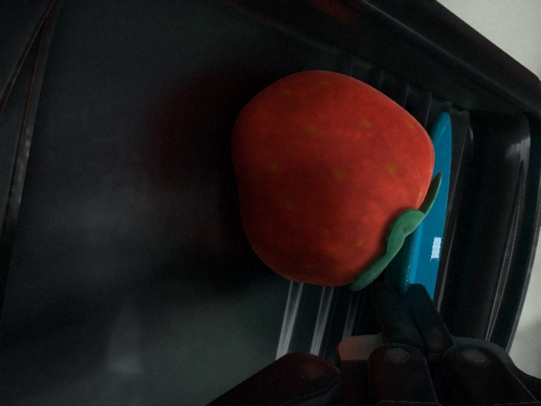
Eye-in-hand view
Measured from the camera, the stuffed strawberry @ column 314, row 224 is 13.6 centimetres away.
Measured from the camera, pixel column 396, row 164 is 13.5 centimetres away.
The distance from the camera to pixel column 442, row 32 is 16.8 centimetres.
The camera sees pixel column 366, row 303 at a depth of 22.2 centimetres.
The distance of pixel column 522, row 263 from pixel column 332, row 163 is about 15.9 centimetres.
Pixel column 522, row 263 and pixel column 203, row 220 differ in depth, and the closer of them is pixel column 203, row 220.
